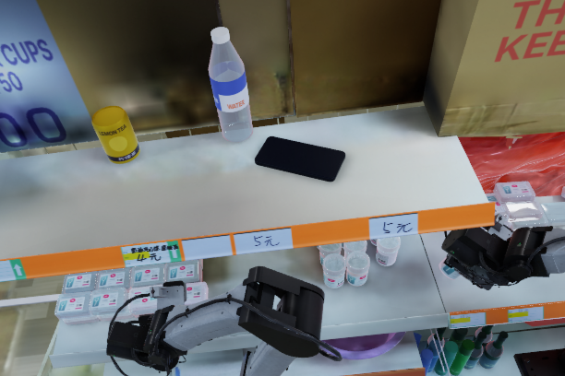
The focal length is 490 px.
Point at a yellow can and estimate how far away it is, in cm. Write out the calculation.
Location: (111, 131)
Endpoints: (104, 107), (129, 162)
Apparent size = √((129 − 104)² + (162 − 107)²) = 60 px
Actual size ≈ 10.9 cm
Depth = focal length × actual size ÷ apparent size = 490 × 10.9 ÷ 60 = 89.0 cm
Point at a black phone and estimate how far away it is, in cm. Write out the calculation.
Location: (294, 157)
Endpoints: (260, 148), (340, 167)
Apparent size = √((340 − 260)² + (167 − 148)²) = 82 px
Actual size ≈ 15.7 cm
Depth = focal length × actual size ÷ apparent size = 490 × 15.7 ÷ 82 = 93.8 cm
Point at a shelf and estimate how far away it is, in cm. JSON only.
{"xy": [111, 206], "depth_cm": 88.9}
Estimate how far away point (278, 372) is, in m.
0.826
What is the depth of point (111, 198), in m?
0.902
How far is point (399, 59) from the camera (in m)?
0.902
